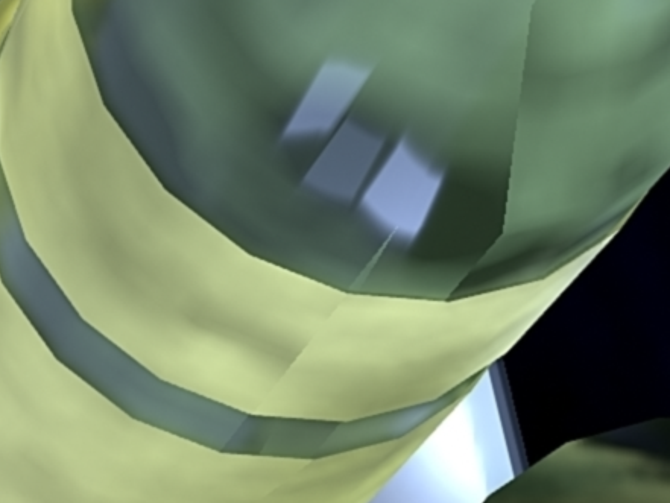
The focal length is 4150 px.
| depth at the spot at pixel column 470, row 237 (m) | 0.434 |
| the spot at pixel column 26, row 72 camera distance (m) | 0.472 |
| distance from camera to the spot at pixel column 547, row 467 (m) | 0.459 |
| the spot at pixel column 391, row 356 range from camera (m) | 0.465 |
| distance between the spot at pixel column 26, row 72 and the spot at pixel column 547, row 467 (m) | 0.075 |
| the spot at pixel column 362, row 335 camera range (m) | 0.459 |
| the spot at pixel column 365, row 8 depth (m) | 0.411 |
